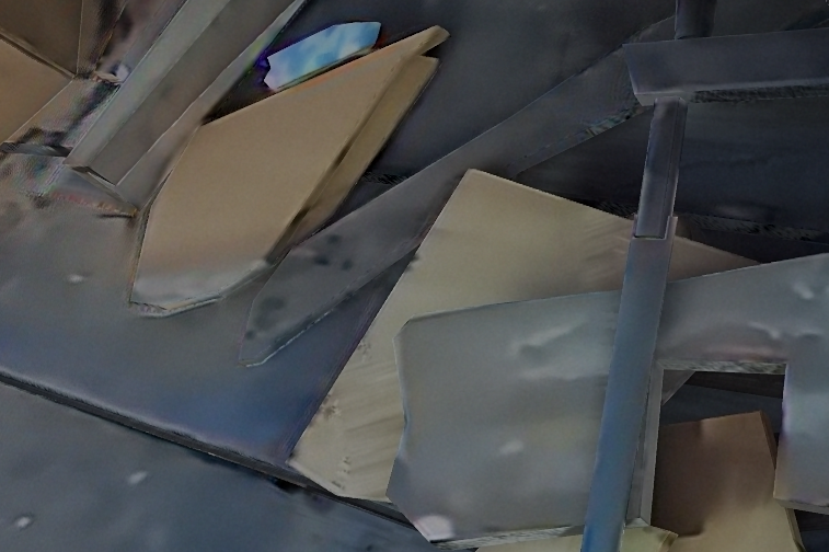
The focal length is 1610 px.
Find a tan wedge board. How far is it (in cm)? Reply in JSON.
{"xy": [286, 152], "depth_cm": 112.4}
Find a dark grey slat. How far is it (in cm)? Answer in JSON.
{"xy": [336, 266], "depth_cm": 105.4}
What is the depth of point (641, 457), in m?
0.797
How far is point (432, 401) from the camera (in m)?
0.871
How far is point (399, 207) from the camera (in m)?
1.040
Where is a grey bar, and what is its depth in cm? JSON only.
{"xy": [769, 61], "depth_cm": 79.6}
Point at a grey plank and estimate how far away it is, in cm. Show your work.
Location: (185, 57)
Edges: (163, 30), (235, 88)
Size in the image = √((235 − 163)² + (88 − 30)²) = 92 px
Real size ≈ 6.7 cm
Depth = focal length × real size / size in the image = 1610 × 6.7 / 92 = 117.2 cm
